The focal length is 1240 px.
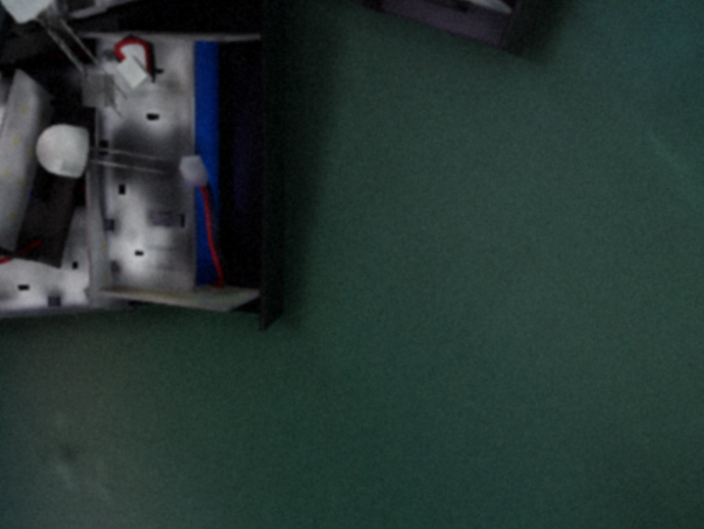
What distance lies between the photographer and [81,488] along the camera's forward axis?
0.37 m

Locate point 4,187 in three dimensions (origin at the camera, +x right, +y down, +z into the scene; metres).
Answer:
(-0.089, -0.020, 0.317)

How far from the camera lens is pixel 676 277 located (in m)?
0.31

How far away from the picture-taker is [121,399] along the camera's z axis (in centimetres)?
36.6

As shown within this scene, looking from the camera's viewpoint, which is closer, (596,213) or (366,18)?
(596,213)

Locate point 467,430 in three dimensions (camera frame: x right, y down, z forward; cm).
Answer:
(3.0, 4.3, 32.6)

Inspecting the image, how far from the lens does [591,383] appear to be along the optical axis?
1.031 ft

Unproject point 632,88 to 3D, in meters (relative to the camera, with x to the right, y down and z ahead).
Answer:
(0.070, -0.044, 0.314)

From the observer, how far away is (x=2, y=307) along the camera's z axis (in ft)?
1.14

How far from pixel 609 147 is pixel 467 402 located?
7.5 centimetres

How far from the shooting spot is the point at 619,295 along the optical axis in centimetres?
31.3

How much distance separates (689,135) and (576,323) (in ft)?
0.18

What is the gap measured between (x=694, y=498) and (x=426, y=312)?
0.08 m

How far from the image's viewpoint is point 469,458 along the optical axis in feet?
1.07

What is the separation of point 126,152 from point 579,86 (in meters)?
0.12

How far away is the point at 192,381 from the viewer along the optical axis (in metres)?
0.36

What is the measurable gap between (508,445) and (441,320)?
0.04m

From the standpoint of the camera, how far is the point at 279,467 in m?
0.35

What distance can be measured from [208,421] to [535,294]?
0.10 m
